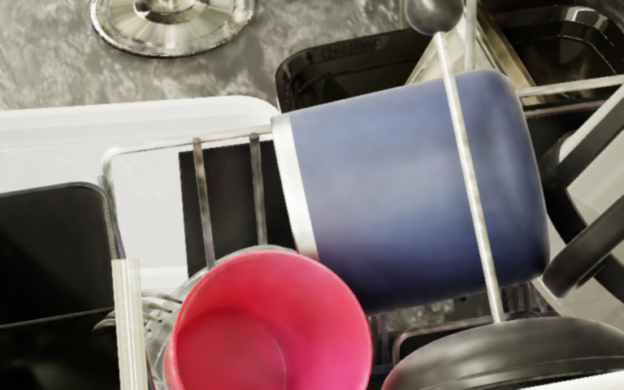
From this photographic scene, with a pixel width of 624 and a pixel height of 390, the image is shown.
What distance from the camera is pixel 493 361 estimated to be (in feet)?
2.457

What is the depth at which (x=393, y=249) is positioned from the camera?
839mm

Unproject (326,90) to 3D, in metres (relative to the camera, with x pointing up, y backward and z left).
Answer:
(0.057, -1.166, -0.008)

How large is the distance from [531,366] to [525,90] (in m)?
0.212

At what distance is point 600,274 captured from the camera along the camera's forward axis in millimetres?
889

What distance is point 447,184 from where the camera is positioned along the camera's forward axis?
835 mm

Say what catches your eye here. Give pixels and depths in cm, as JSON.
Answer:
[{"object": "fork", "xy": [107, 322], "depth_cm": 80.7}, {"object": "drinking straw", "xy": [132, 366], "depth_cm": 77.3}]

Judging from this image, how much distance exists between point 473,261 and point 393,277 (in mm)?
32

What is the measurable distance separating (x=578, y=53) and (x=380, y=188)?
0.373 m

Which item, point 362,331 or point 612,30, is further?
point 612,30

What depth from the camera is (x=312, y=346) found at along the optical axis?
864mm

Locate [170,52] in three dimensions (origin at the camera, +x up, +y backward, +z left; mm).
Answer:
(82, -1236, 82)

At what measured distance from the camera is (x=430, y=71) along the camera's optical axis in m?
1.104

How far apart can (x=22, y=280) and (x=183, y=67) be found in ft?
1.057

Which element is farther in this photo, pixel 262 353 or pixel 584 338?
pixel 262 353

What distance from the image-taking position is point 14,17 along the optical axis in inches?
50.16

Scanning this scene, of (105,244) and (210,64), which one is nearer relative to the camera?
(105,244)

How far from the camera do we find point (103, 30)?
1.254 metres
